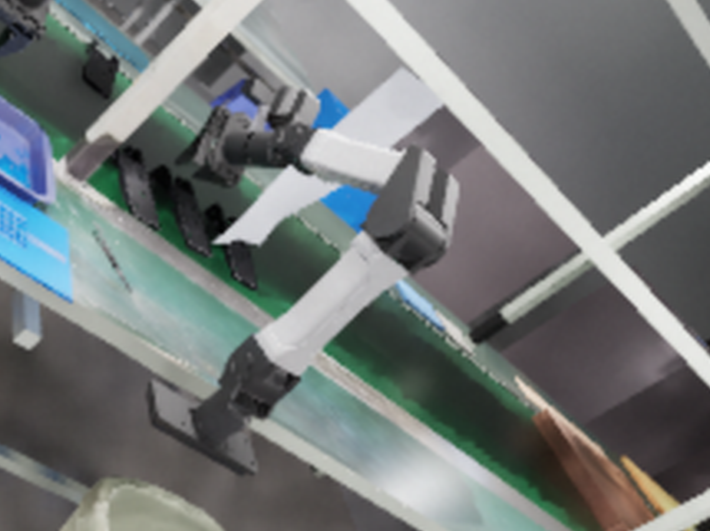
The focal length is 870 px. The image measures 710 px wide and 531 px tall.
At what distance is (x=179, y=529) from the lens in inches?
61.29

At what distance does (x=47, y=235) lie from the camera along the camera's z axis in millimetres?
1160

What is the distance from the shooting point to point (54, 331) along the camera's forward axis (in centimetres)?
244.3

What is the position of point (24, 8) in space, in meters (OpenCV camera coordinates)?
(-0.392, -0.308, 0.985)

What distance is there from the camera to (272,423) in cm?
139.9

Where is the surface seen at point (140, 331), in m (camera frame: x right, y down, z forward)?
(-0.312, 0.095, 1.218)

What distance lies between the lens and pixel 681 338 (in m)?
2.045

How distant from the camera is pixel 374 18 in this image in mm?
1359

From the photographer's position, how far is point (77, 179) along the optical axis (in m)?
1.350

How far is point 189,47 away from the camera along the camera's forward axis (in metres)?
1.290

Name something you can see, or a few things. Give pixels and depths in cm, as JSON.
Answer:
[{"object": "hanging white strip", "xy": [401, 97], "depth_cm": 147.9}, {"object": "blue mat", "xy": [1, 229], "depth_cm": 106.3}]
